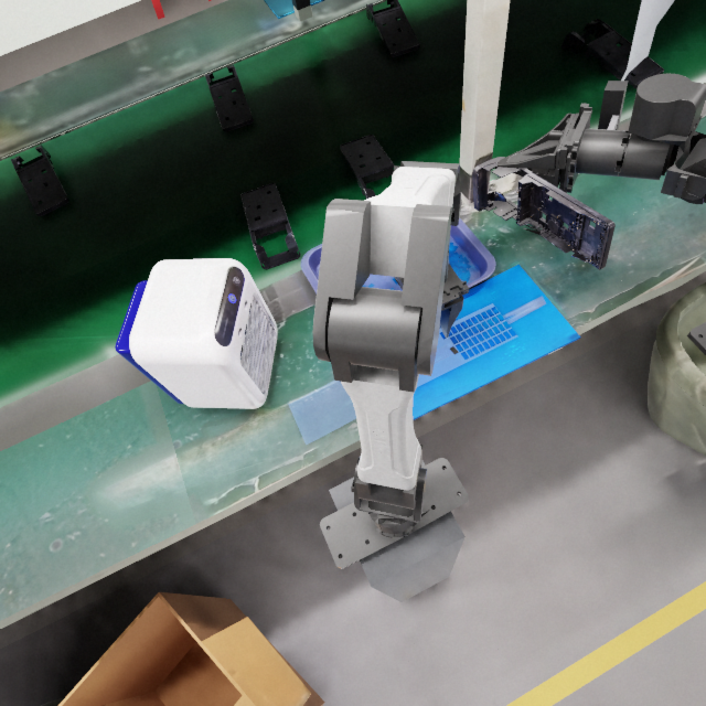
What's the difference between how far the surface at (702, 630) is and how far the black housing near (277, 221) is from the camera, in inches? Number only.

8.0

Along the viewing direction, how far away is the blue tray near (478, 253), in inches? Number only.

32.8

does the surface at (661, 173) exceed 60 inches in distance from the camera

no

